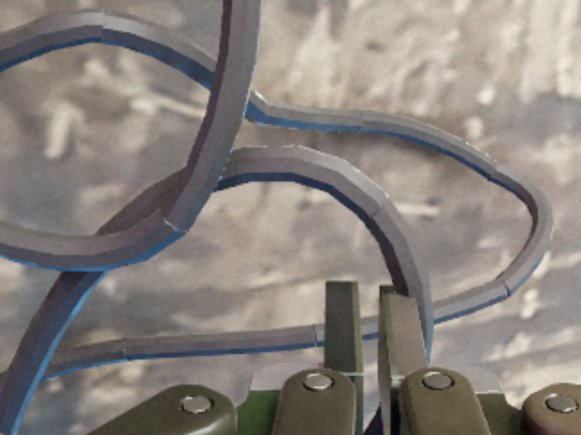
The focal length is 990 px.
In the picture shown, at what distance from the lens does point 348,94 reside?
1.023 ft

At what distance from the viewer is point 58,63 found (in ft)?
0.876

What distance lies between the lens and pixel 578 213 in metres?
0.395

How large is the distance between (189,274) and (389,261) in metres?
0.151

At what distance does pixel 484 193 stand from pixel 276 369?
211mm

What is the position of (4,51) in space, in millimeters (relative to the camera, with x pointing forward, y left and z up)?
(211, 60, 35)

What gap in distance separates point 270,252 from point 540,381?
184 mm

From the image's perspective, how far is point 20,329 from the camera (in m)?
0.318

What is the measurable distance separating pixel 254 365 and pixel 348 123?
11.2 cm

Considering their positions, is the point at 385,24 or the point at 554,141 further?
the point at 554,141

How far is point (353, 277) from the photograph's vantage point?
0.365 meters

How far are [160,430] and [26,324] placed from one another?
18.3cm

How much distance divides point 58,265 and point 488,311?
0.815 feet

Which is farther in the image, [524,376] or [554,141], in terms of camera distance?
[524,376]

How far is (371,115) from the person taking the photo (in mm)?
314

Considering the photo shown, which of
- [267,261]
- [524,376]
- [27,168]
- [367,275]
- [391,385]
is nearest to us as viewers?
[391,385]

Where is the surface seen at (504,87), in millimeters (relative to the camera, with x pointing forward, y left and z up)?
(337, -74, 45)

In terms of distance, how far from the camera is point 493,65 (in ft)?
1.079

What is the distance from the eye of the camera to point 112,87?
0.278 meters

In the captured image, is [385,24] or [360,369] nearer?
[360,369]

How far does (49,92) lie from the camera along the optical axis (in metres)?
0.271

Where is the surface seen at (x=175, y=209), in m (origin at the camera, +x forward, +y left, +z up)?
(0.189, 0.022, 0.002)

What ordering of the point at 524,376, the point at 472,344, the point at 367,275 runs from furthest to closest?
the point at 524,376, the point at 472,344, the point at 367,275
